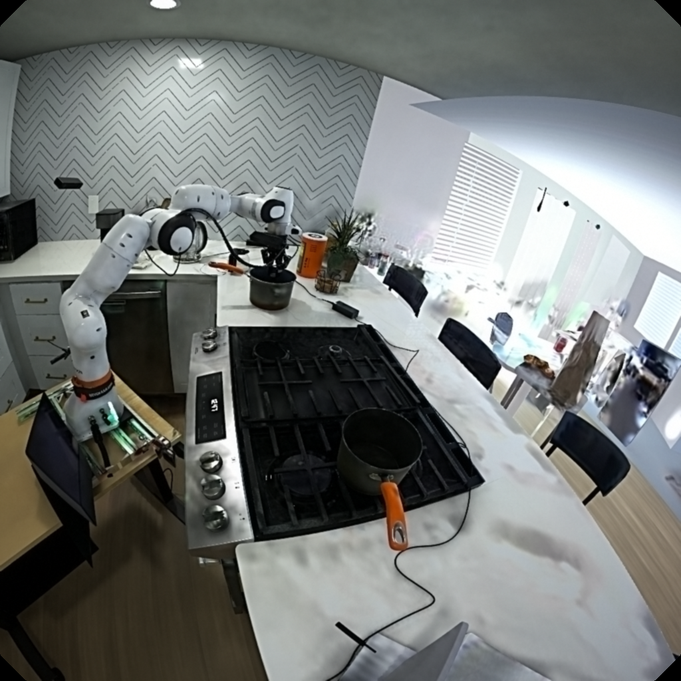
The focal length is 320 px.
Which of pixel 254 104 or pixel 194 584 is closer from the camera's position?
pixel 194 584

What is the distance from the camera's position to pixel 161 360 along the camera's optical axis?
64.19 inches

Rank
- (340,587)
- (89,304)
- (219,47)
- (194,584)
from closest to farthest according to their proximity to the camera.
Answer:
(340,587)
(89,304)
(194,584)
(219,47)

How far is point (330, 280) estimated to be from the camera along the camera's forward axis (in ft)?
5.112

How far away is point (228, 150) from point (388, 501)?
201.3 centimetres

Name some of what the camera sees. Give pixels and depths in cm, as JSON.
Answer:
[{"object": "bar stool", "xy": [573, 443], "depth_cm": 93.7}, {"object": "orange canister", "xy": [313, 264], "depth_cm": 161.8}, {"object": "stovetop grate", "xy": [310, 523], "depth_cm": 53.8}, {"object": "pot", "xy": [385, 451], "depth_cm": 71.6}]

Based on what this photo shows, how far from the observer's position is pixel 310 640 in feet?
1.151

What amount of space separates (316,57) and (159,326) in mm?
1891

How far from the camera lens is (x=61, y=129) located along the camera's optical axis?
1126 mm

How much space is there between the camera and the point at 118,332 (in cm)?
144.6

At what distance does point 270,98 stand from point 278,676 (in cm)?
238.0

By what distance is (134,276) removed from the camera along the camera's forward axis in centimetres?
130.9

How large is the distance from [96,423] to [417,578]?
92.2 centimetres

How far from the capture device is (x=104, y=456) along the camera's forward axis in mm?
688

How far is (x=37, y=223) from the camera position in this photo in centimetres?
136.5

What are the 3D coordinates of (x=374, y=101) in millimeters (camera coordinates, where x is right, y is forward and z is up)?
(225, 1717, 1604)

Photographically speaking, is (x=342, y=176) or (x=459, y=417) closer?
(x=459, y=417)

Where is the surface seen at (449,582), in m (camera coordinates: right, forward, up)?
(0.213, 0.476, -0.475)
